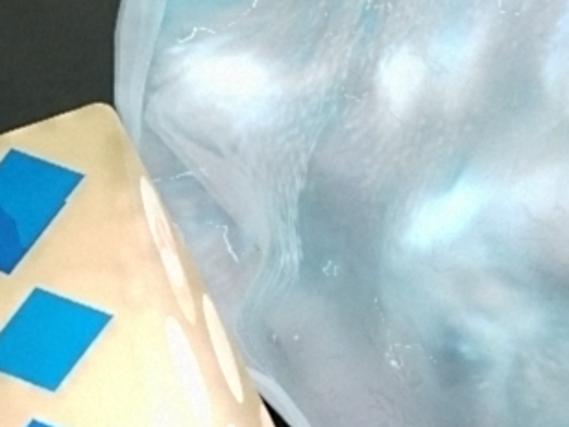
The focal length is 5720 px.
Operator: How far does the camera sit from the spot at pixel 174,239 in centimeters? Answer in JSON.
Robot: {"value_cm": 54.0}
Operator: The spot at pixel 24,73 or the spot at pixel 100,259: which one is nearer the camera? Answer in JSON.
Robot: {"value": "spot at pixel 100,259"}
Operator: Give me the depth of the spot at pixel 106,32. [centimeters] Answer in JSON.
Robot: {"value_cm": 78.9}
